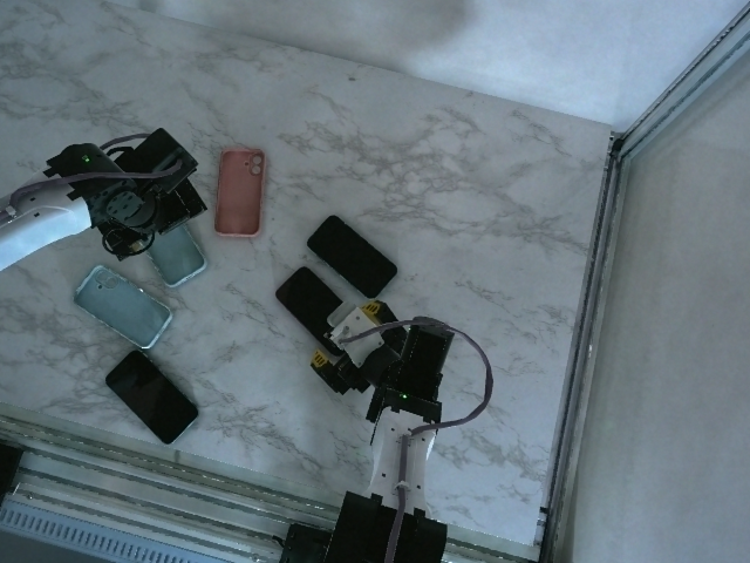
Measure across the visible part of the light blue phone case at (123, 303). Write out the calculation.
Actual size ~ 7.5 cm
Edge pixels: (109, 327), (135, 286)
Size in the image = sqrt((135 - 109)**2 + (327 - 286)**2) = 49 px
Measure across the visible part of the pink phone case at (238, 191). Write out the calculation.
Actual size ~ 7.6 cm
Edge pixels: (218, 190), (263, 194)
Size in the image = sqrt((263 - 218)**2 + (194 - 190)**2) = 45 px
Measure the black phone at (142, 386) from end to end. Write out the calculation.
Actual size ~ 14.8 cm
Edge pixels: (119, 363), (185, 430)
Size in the image = sqrt((185 - 119)**2 + (430 - 363)**2) = 94 px
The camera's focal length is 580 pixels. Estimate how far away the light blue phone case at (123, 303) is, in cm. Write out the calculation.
Distance = focal length * actual size / size in the image = 580 * 7.5 / 49 = 88.8 cm
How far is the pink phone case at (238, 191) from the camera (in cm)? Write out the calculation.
Distance = focal length * actual size / size in the image = 580 * 7.6 / 45 = 98.0 cm
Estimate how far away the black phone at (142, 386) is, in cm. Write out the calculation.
Distance = focal length * actual size / size in the image = 580 * 14.8 / 94 = 91.3 cm
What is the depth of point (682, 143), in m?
0.863
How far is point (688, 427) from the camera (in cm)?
65.7
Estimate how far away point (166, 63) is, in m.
1.020
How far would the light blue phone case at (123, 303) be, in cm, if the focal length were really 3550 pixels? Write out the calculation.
Distance = focal length * actual size / size in the image = 3550 * 7.5 / 49 = 543.4 cm
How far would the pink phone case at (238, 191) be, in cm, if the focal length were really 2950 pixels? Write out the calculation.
Distance = focal length * actual size / size in the image = 2950 * 7.6 / 45 = 498.2 cm
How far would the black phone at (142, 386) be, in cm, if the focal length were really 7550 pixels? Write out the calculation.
Distance = focal length * actual size / size in the image = 7550 * 14.8 / 94 = 1188.7 cm
